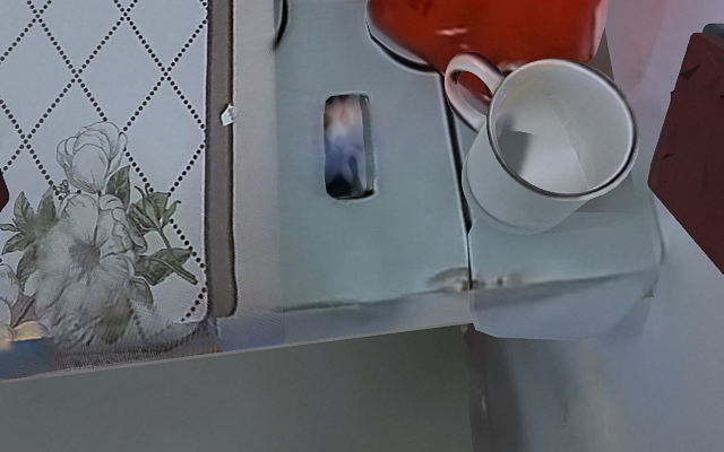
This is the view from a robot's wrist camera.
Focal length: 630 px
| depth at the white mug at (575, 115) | 432 millimetres |
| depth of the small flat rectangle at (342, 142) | 476 millimetres |
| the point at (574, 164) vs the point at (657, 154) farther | the point at (574, 164) |
